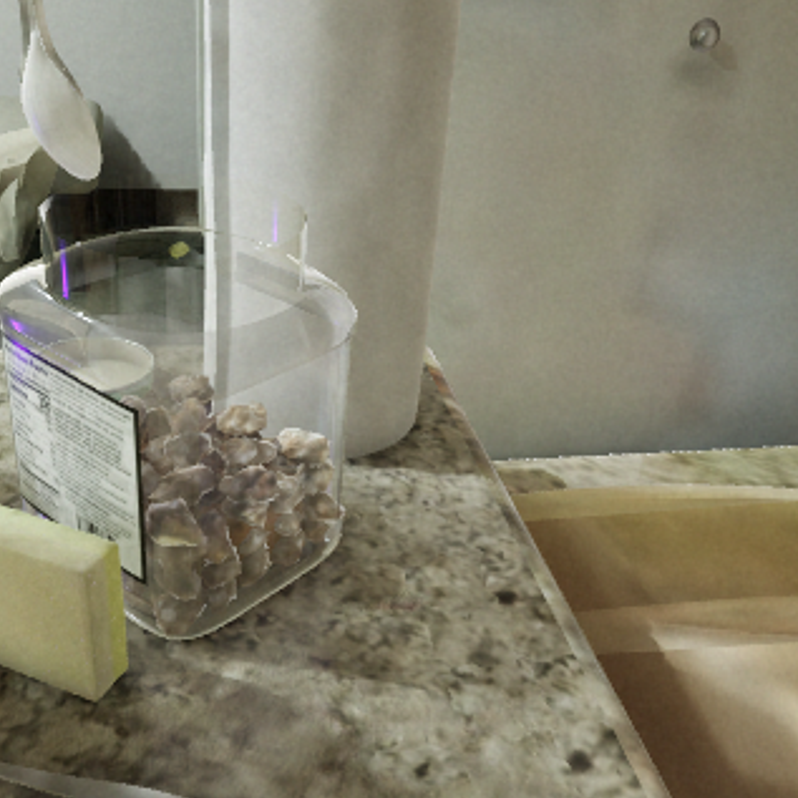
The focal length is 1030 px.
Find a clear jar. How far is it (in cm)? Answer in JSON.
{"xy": [179, 280], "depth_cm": 38.2}
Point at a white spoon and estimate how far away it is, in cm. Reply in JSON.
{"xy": [51, 119], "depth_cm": 37.9}
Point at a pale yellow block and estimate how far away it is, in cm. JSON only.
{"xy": [23, 597], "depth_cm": 40.1}
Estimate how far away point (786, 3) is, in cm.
187.6
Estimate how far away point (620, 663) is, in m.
0.599
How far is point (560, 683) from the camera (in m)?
0.446
